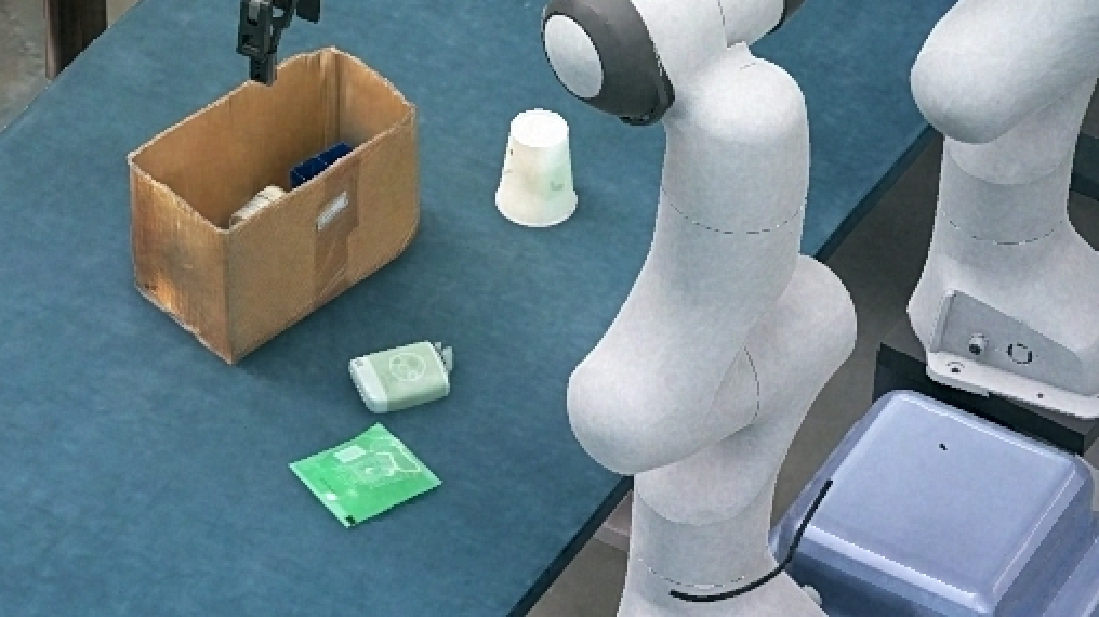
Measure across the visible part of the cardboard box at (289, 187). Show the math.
True size ≈ 29.7 cm
Edges: (136, 287), (415, 106)
Size in the image = sqrt((415 - 136)^2 + (287 - 106)^2) = 333 px
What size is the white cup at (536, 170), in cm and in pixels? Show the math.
True size ≈ 10.5 cm
Edges: (536, 110), (536, 226)
Size in the image = 226 - 110 = 116 px
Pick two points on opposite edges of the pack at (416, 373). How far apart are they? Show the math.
True size ≈ 8.9 cm
Edges: (357, 389), (452, 365)
Size in the image = sqrt((452 - 357)^2 + (389 - 365)^2) = 98 px
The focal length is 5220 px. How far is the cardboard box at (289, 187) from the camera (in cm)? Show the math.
Distance = focal length * true size / size in the image = 5220 * 29.7 / 333 = 465.6 cm
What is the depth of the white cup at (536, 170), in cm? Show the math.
Distance = focal length * true size / size in the image = 5220 * 10.5 / 116 = 472.5 cm
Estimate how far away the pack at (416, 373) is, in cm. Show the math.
Distance = focal length * true size / size in the image = 5220 * 8.9 / 98 = 474.1 cm
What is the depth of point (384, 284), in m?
4.666
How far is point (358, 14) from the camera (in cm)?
495.5
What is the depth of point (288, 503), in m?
4.455
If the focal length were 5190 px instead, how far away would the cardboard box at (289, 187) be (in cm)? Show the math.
Distance = focal length * true size / size in the image = 5190 * 29.7 / 333 = 462.9 cm
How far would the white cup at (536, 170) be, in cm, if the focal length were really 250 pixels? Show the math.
Distance = focal length * true size / size in the image = 250 * 10.5 / 116 = 22.6 cm
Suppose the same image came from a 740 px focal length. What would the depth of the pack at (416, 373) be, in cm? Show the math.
Distance = focal length * true size / size in the image = 740 * 8.9 / 98 = 67.2 cm
